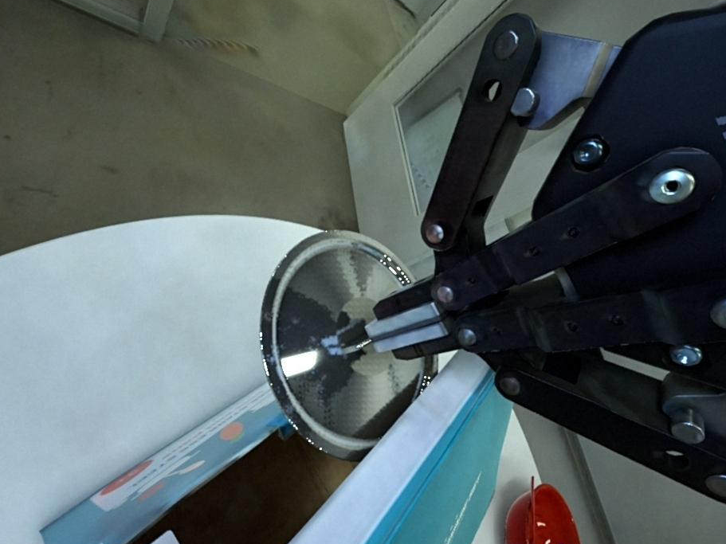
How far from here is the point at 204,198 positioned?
1207 mm

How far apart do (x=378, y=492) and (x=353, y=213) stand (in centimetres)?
162.7

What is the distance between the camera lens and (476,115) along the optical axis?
8.8 cm

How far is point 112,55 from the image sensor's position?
1.18 metres

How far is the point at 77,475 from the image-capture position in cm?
24.4

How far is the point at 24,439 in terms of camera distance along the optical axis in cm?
23.4

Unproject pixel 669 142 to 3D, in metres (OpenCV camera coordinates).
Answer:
(0.060, -0.025, 0.069)

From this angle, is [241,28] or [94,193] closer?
[94,193]

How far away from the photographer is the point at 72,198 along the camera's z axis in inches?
37.35

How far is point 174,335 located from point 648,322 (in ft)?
1.12

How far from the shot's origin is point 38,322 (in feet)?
0.86

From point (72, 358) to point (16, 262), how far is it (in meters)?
0.08

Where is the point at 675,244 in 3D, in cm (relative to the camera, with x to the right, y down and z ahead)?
(6.5, -0.6, 7.3)

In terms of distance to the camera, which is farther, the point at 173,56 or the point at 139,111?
the point at 173,56

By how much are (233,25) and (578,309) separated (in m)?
2.02

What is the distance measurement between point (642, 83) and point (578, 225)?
29mm

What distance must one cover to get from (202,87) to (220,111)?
0.11m

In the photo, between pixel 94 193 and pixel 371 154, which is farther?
pixel 371 154

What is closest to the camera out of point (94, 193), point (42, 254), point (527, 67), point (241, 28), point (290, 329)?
point (527, 67)

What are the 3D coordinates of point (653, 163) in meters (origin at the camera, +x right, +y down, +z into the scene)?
(0.054, -0.020, 0.065)

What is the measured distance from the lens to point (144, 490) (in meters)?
0.19

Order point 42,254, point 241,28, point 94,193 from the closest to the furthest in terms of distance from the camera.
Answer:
point 42,254
point 94,193
point 241,28

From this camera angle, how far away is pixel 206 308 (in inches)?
13.65
